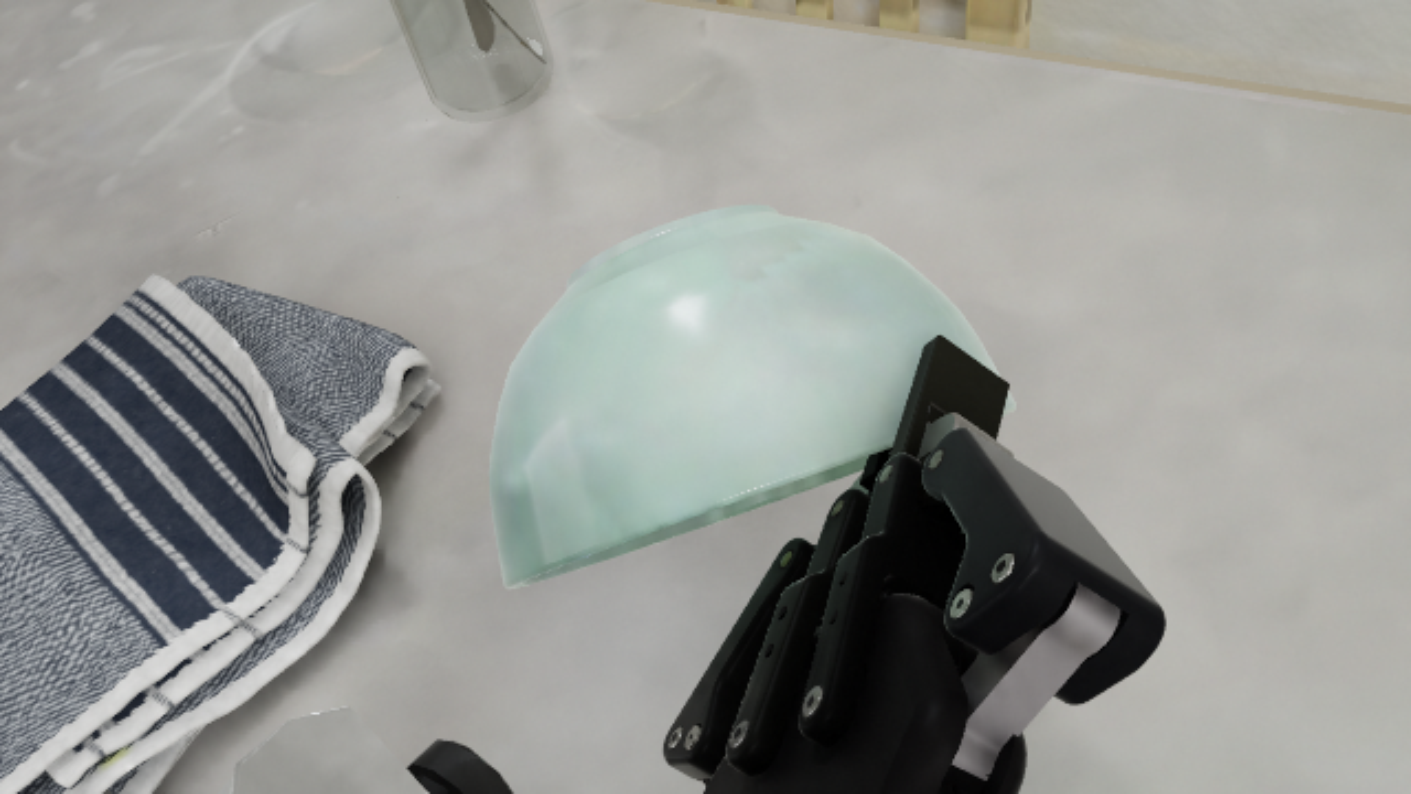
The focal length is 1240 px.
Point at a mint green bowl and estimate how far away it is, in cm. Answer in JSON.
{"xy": [708, 320], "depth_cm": 28.4}
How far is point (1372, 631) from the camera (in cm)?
42.1
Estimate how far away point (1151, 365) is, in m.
0.515
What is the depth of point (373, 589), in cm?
51.4
